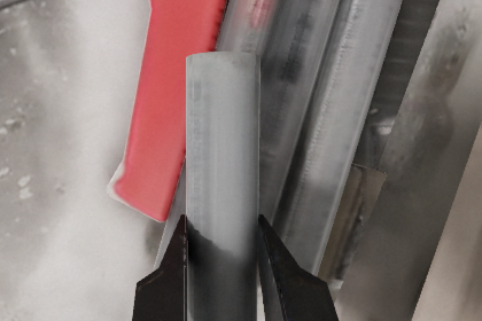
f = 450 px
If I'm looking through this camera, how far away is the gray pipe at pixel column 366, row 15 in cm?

17.6 cm

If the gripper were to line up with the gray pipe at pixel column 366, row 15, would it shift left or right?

right

